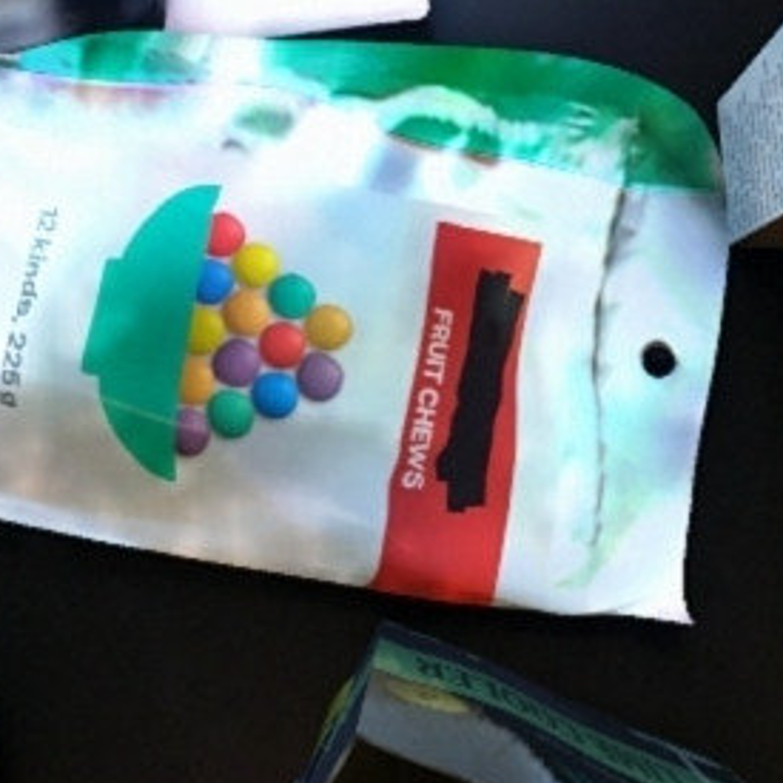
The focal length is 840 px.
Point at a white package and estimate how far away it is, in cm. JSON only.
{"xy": [437, 391], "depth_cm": 20.4}
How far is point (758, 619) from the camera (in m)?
0.216
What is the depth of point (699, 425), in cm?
21.7
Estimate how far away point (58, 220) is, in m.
0.185
